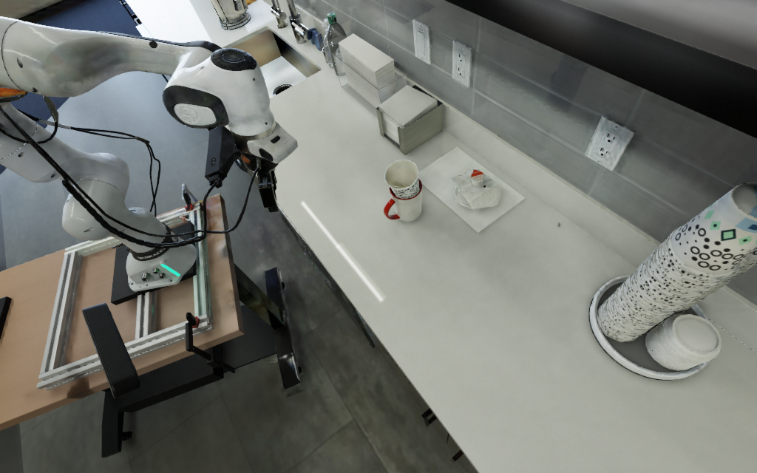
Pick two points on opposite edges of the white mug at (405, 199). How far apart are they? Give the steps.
Actual size ≈ 8.5 cm
Endpoints: (390, 199), (421, 200)
Size in the image = √((421 - 390)² + (200 - 199)²) = 31 px
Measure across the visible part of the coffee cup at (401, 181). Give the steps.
Actual size ≈ 10.1 cm
Endpoints: (401, 159), (401, 198)
Size in the image = 198 - 159 = 39 px
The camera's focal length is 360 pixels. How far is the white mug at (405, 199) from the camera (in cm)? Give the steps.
Depth = focal length · actual size / size in the image = 360 · 8.5 / 31 = 98.7 cm
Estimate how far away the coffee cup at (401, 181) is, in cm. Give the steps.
Depth = focal length · actual size / size in the image = 360 · 10.1 / 39 = 93.2 cm
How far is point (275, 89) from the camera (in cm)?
181.2
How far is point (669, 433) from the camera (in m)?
0.693
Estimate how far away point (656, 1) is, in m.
0.337
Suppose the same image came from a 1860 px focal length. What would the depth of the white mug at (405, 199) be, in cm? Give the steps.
Depth = focal length · actual size / size in the image = 1860 · 8.5 / 31 = 510.0 cm
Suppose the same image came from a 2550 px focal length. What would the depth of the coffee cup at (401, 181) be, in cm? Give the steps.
Depth = focal length · actual size / size in the image = 2550 · 10.1 / 39 = 660.4 cm
